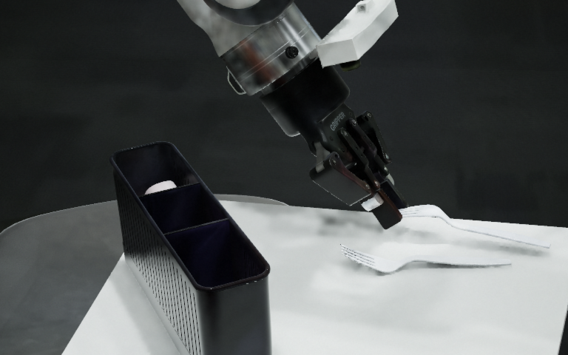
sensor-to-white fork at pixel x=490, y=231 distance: 1.146 m
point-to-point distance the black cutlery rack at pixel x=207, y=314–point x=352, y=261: 0.263 m
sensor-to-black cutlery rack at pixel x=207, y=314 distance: 0.905 m
